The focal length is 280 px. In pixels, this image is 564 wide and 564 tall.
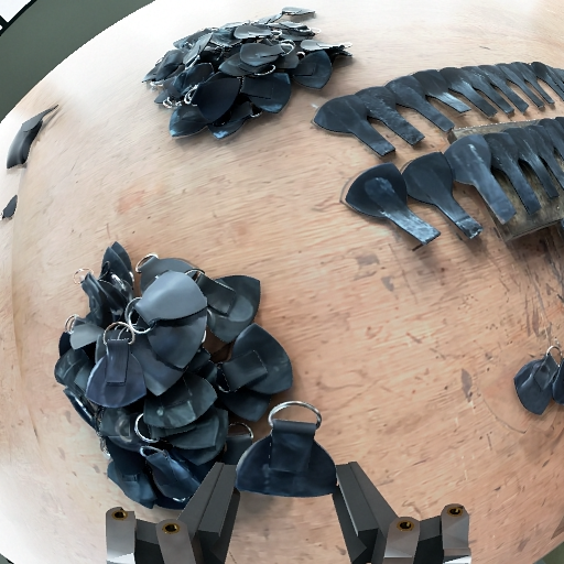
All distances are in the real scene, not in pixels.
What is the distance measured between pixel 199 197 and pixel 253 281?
0.10 m

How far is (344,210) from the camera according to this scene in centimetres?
21.7

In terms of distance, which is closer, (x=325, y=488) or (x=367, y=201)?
(x=325, y=488)

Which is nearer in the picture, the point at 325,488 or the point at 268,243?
the point at 325,488

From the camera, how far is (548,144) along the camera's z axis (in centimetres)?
17.4

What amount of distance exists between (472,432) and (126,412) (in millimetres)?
261

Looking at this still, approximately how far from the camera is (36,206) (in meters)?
0.30

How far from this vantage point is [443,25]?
250 millimetres

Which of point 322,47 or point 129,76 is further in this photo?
point 129,76

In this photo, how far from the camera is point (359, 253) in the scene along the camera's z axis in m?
0.21

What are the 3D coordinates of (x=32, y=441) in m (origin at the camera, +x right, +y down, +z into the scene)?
(-0.330, 0.211, 0.228)

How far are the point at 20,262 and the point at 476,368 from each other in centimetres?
54.5

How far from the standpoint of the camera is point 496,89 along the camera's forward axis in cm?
21.6

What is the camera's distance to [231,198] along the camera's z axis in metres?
0.24

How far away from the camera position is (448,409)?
0.17 metres

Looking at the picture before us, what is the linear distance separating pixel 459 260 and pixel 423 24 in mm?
369

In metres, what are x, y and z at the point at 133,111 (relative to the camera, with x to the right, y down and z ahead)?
(-0.197, -0.226, 0.294)
